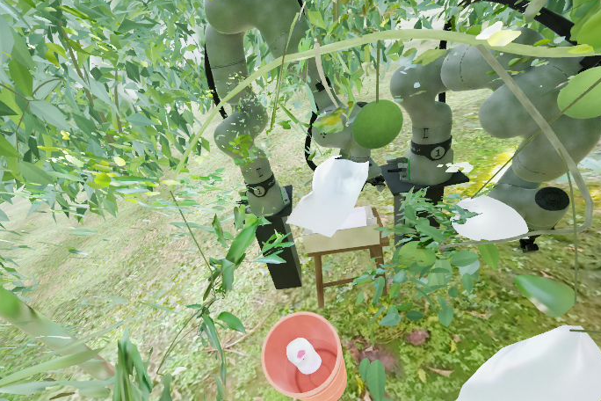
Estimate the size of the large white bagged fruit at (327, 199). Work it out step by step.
Real size ≈ 13.4 cm
Edges: (311, 230), (350, 160)
Apparent size = √((350 − 311)² + (230 − 160)²) = 80 px
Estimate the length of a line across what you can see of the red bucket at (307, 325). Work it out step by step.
Real size ≈ 27.0 cm
Edges: (262, 368), (341, 352)
Apparent size = √((341 − 262)² + (368 − 352)²) = 81 px
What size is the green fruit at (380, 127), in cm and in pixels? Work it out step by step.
Real size ≈ 6.5 cm
Edges: (361, 108), (393, 140)
Apparent size = √((393 − 361)² + (140 − 108)²) = 45 px
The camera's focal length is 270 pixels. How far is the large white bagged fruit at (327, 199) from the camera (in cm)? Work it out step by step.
Depth = focal length × real size ÷ apparent size = 270 × 13.4 ÷ 80 = 45.2 cm
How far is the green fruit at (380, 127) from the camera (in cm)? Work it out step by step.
Depth = focal length × real size ÷ apparent size = 270 × 6.5 ÷ 45 = 39.0 cm
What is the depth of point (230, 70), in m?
0.79
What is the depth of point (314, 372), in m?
1.08
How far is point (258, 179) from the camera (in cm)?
99.6
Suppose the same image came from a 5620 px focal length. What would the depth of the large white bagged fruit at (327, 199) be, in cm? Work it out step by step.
Depth = focal length × real size ÷ apparent size = 5620 × 13.4 ÷ 80 = 941.4 cm
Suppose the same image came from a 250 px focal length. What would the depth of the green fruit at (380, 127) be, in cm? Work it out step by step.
Depth = focal length × real size ÷ apparent size = 250 × 6.5 ÷ 45 = 36.1 cm
